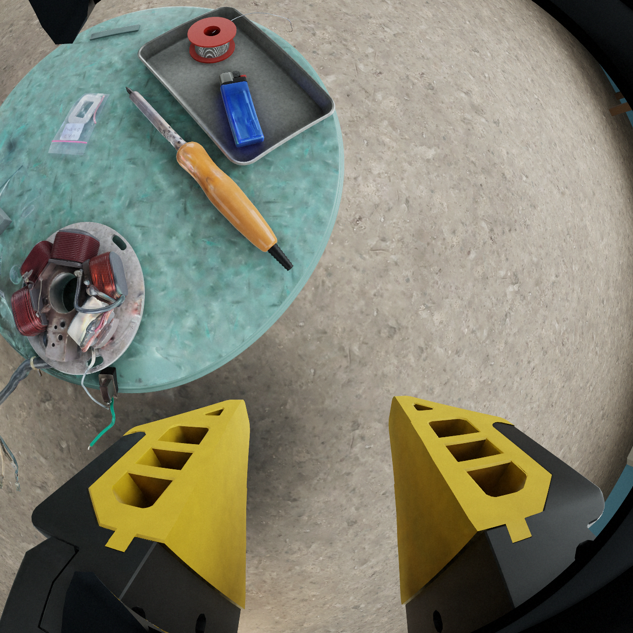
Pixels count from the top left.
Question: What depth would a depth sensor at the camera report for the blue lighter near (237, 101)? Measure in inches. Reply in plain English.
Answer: The blue lighter near (237, 101) has a depth from the camera of 8.7 inches.

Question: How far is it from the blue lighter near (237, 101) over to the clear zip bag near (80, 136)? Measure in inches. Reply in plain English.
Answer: The actual distance between the blue lighter near (237, 101) and the clear zip bag near (80, 136) is close to 5.9 inches.

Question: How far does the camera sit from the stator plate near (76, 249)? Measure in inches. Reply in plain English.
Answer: The distance between the lens and the stator plate near (76, 249) is 6.9 inches.

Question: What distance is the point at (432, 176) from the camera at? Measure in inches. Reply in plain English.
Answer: From the viewpoint of this photo, the point at (432, 176) is 31.8 inches away.

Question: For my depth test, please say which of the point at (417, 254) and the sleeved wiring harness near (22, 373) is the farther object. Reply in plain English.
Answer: Of the point at (417, 254) and the sleeved wiring harness near (22, 373), the one farther from the camera is the point at (417, 254).

